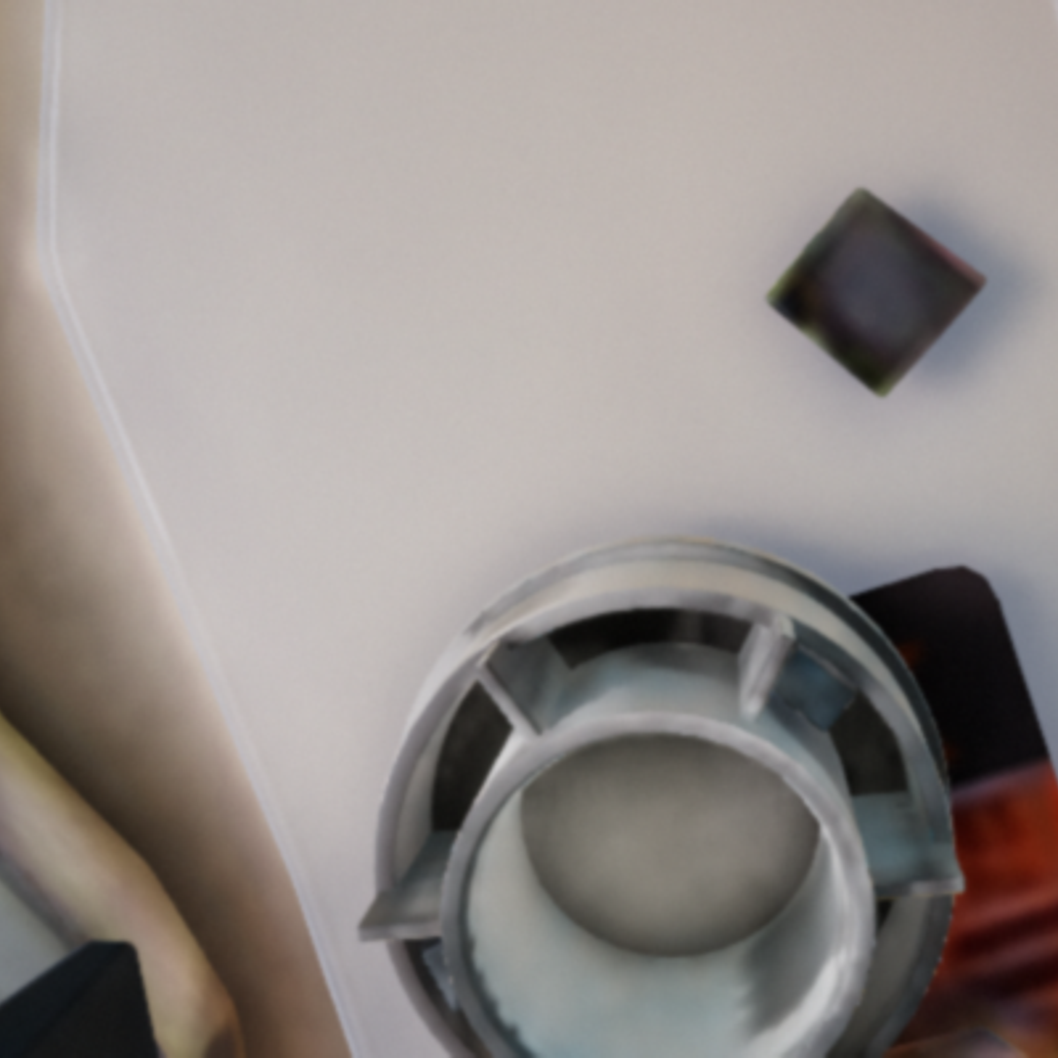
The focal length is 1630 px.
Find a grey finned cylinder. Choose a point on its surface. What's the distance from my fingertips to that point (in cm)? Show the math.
Where the fingertips would meet: pixel (677, 1023), depth ≈ 10.8 cm
Grey finned cylinder: pixel (747, 778), depth ≈ 14.8 cm
Forward = object depth - fingertip depth = 14.8 - 10.8 = 4.0 cm
Right of the fingertips ≈ 0.6 cm
Down from the fingertips ≈ -1.0 cm
Distance = sqrt(forward^2 + right^2 + down^2) = sqrt(4.0^2 + 0.6^2 + (-1.0)^2) = 4.2 cm
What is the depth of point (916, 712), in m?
0.144
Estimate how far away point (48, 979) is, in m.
0.098
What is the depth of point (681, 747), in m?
0.148
